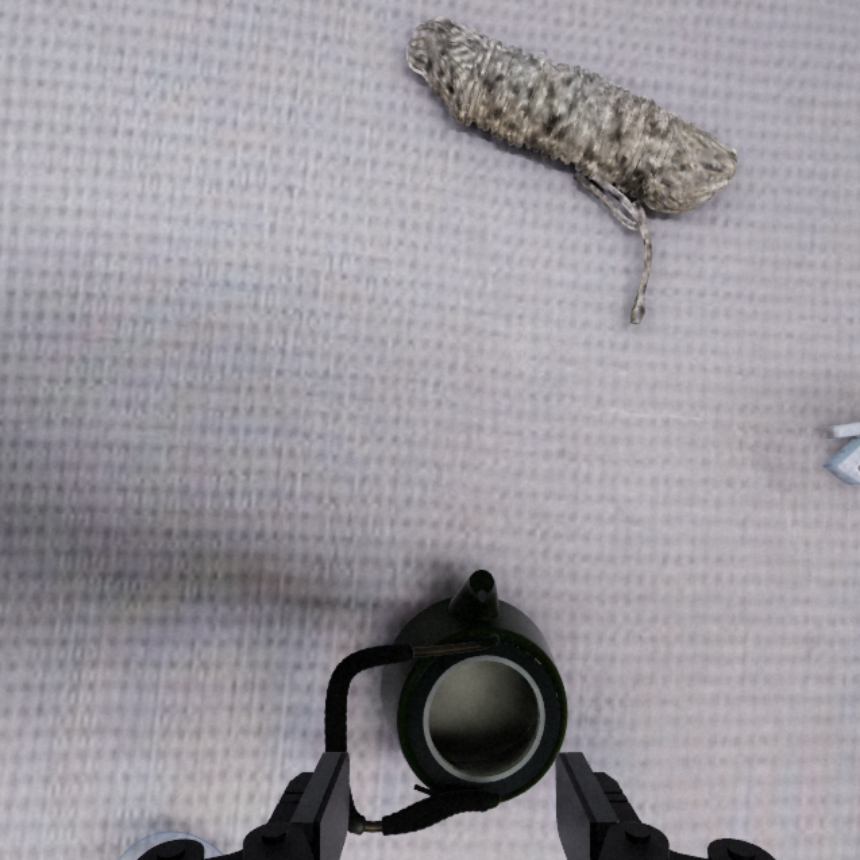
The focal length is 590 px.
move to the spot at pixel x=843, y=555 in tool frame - right: 24.6 centimeters, then up: 4.0 centimeters, then forward: 20.5 centimeters
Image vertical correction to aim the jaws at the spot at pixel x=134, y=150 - up
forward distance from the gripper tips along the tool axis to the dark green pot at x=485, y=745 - 17.6 centimeters
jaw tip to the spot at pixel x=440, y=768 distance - 13.2 centimeters
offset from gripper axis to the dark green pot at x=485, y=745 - right: 2.1 centimeters, then down: 6.2 centimeters
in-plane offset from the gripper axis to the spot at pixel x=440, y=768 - left: 0.4 centimeters, then down: 5.0 centimeters
